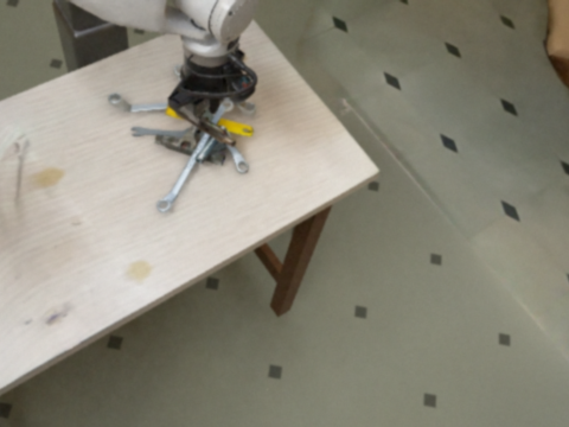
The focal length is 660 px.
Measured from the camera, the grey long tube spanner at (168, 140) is 1.1 m away.
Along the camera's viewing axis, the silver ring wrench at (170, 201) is 1.1 m out.
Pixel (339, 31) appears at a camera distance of 2.3 m.
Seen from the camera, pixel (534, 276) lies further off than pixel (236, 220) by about 0.9 m.
